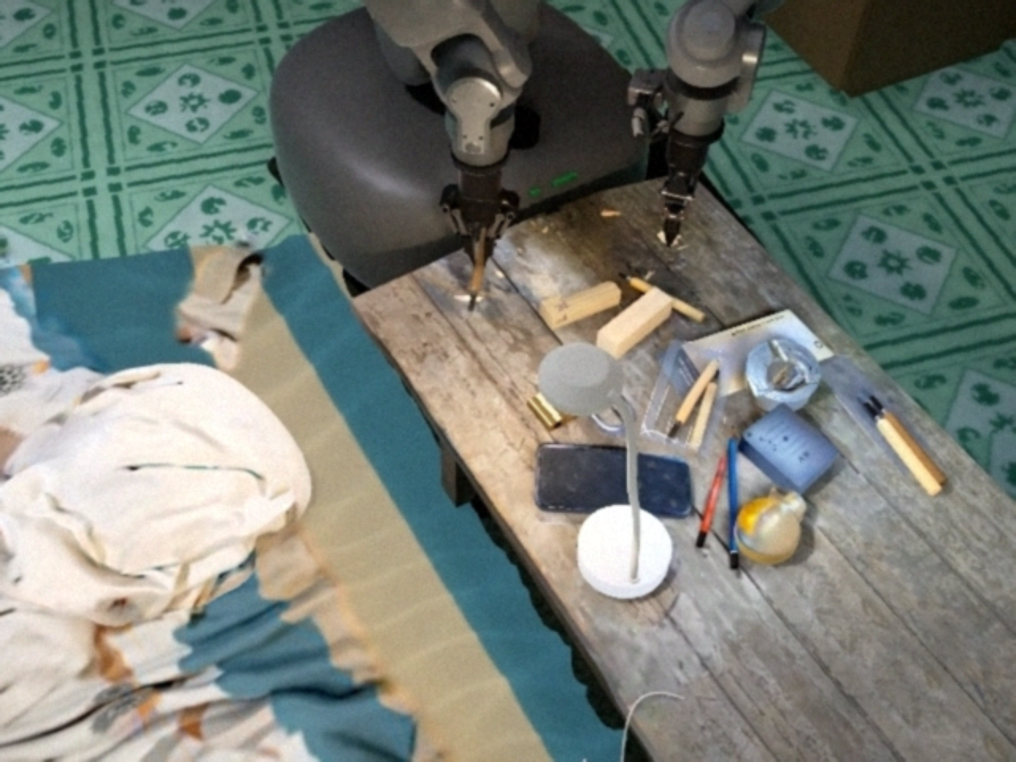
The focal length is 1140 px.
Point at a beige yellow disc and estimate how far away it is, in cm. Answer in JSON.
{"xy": [778, 518], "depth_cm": 123.6}
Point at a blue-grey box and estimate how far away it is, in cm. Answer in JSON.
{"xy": [789, 451], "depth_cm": 129.1}
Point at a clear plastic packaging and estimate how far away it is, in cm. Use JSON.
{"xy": [677, 375], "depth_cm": 138.3}
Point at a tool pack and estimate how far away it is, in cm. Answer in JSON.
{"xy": [872, 407], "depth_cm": 135.7}
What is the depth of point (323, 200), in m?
1.682
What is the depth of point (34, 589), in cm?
144.0
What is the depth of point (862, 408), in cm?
136.3
